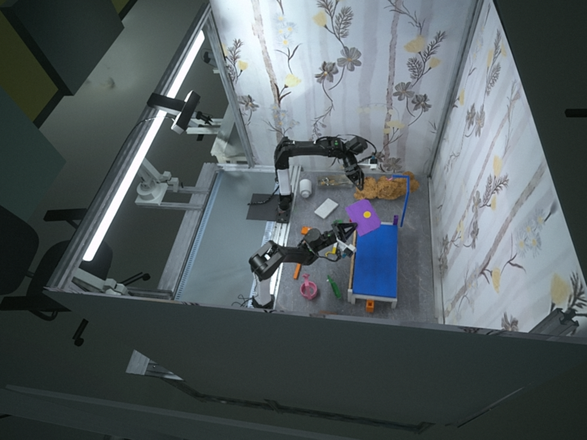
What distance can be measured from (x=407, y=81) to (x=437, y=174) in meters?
0.540

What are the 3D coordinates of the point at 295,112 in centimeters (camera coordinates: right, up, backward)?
(0.8, 54.9, -191.0)

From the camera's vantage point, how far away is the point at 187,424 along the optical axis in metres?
0.760

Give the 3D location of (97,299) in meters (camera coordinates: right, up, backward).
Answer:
(-0.415, -0.168, -0.793)

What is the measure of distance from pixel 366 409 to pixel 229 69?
1583 mm

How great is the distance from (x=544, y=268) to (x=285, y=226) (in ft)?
4.268

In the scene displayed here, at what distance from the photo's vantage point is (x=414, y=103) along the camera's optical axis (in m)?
1.755

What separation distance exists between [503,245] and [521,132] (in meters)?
0.310

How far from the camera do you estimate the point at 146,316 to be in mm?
846

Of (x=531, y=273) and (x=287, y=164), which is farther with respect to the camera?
(x=287, y=164)

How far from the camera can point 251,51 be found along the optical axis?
65.73 inches

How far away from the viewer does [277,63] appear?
1.696 meters

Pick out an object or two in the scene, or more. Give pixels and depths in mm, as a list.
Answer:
- grey tray (337, 178): 2114 mm
- bed (378, 264): 1677 mm
- headboard (363, 211): 1603 mm

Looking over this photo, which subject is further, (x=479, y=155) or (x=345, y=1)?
(x=345, y=1)

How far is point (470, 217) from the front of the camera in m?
1.386

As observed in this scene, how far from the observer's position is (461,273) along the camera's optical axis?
4.821ft

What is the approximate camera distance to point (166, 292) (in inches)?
71.13

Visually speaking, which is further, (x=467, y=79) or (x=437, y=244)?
(x=437, y=244)
